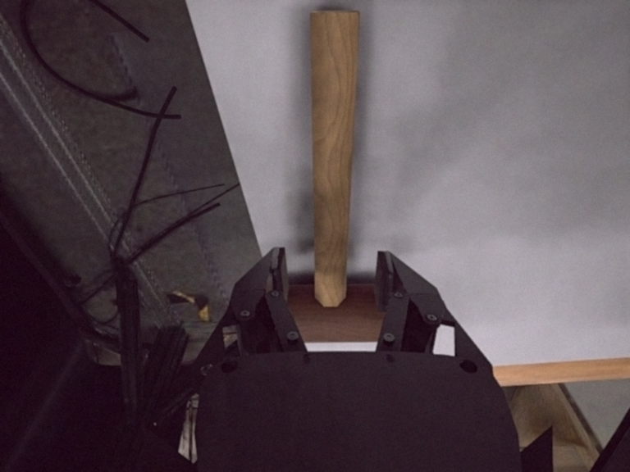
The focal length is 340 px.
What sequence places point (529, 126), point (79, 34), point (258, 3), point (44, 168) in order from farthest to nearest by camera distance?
point (44, 168) → point (79, 34) → point (529, 126) → point (258, 3)

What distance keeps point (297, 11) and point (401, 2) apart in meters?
0.040

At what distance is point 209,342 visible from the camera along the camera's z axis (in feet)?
0.386

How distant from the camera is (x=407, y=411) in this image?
75 millimetres

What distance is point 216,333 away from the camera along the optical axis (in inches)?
4.76

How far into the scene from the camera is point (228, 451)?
0.222 ft

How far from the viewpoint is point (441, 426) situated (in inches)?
2.84

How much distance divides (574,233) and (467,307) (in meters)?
0.080

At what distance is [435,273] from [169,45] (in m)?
0.701

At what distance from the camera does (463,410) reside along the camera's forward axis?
0.075m

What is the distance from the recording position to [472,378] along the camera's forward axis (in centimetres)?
8.2

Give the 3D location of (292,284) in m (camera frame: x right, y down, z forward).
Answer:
(-0.015, 0.032, 0.227)

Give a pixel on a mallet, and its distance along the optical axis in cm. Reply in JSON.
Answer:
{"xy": [356, 308], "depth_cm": 20.0}

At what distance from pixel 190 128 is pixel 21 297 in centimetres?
64.7

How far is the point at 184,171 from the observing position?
839mm

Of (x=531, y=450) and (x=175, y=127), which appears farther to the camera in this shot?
(x=175, y=127)

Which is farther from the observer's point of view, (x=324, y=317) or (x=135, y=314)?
(x=135, y=314)

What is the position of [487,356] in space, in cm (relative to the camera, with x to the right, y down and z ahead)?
(14.1, 9.8, 28.0)
